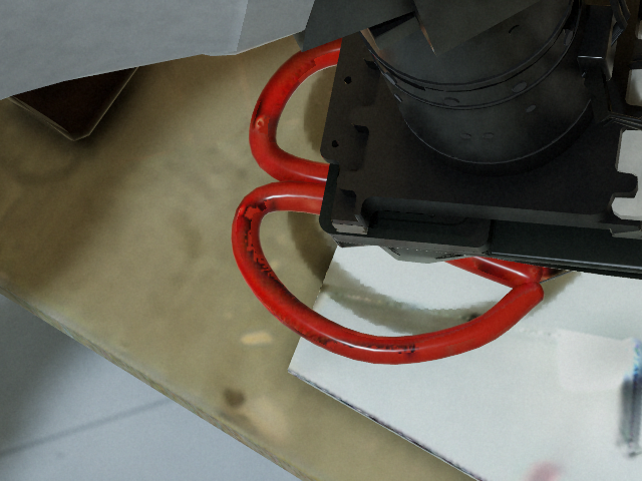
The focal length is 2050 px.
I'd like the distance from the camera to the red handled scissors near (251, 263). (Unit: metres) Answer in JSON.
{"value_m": 0.668}
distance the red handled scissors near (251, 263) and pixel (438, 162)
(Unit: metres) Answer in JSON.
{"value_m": 0.117}
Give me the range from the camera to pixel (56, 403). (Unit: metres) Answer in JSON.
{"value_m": 1.397}
